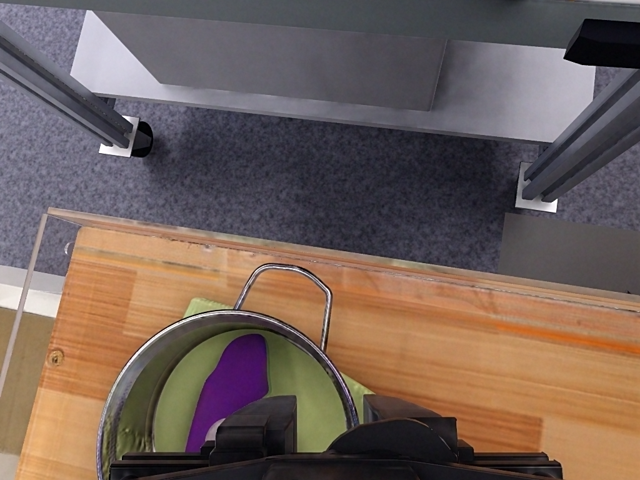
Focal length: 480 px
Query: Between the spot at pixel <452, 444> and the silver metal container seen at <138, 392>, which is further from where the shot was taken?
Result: The silver metal container seen at <138, 392>.
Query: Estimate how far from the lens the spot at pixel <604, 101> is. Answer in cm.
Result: 40 cm.
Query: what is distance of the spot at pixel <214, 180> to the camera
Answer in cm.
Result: 77 cm.
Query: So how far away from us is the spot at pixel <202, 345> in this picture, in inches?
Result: 8 in.
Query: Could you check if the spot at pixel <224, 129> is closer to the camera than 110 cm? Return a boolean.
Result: True
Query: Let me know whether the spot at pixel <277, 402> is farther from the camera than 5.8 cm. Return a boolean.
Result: True
